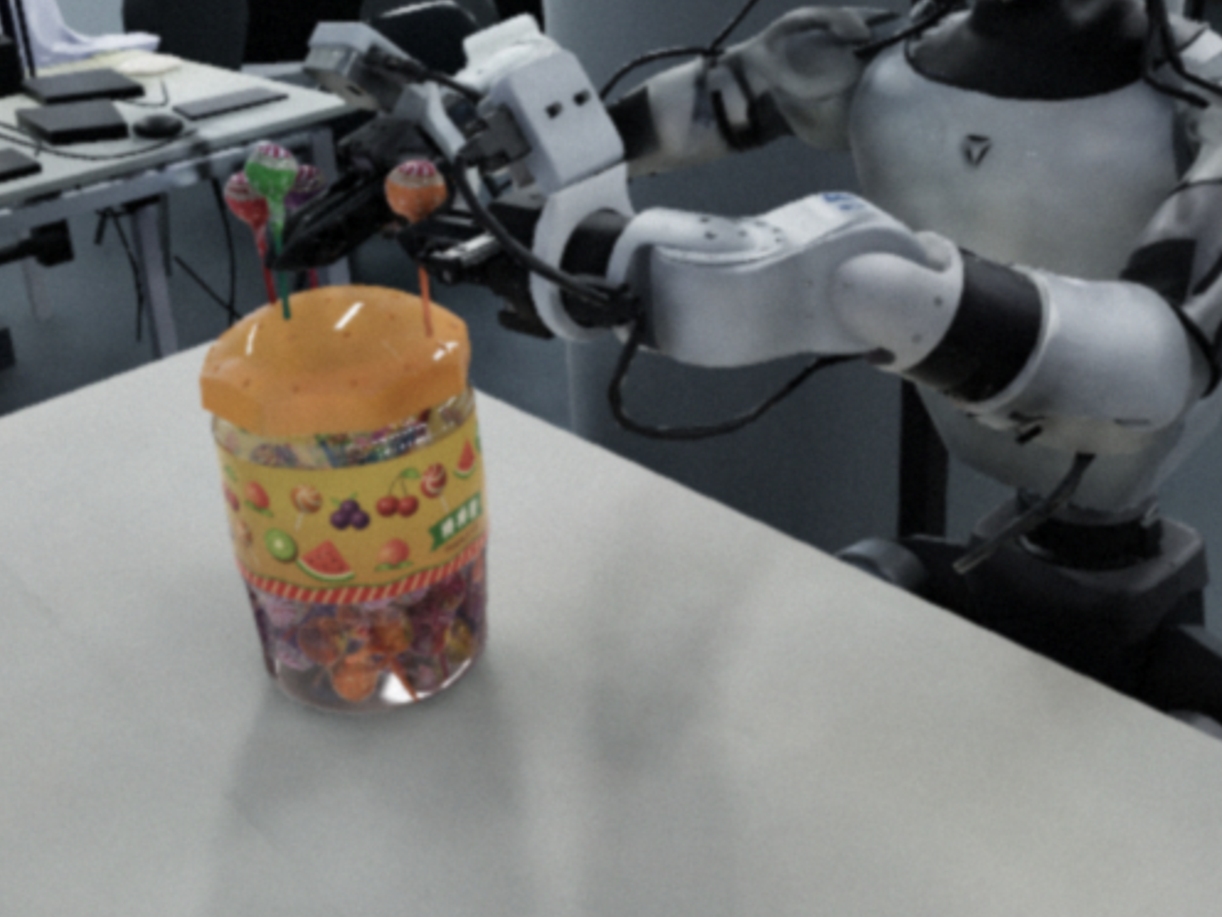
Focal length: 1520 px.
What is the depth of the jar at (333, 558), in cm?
84.8
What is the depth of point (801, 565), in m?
0.962
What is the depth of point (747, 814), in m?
0.754
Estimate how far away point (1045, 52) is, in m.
0.811
